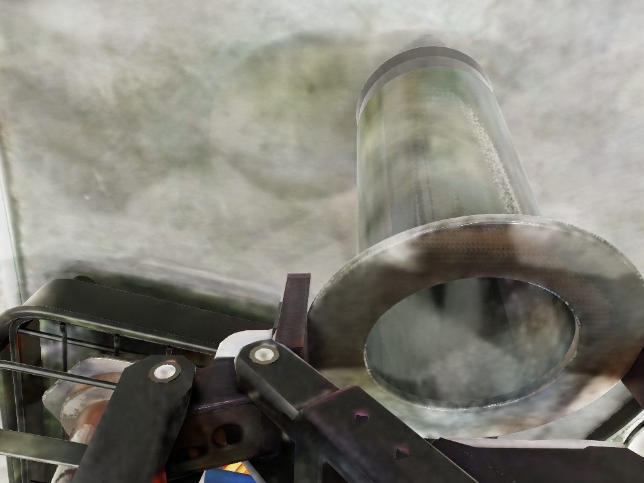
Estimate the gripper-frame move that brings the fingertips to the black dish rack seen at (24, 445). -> left by 0.154 m; down by 0.082 m; forward by 0.020 m
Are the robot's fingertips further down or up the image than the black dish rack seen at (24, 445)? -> up
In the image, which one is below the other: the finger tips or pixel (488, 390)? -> pixel (488, 390)
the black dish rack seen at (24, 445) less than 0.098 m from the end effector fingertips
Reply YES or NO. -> NO
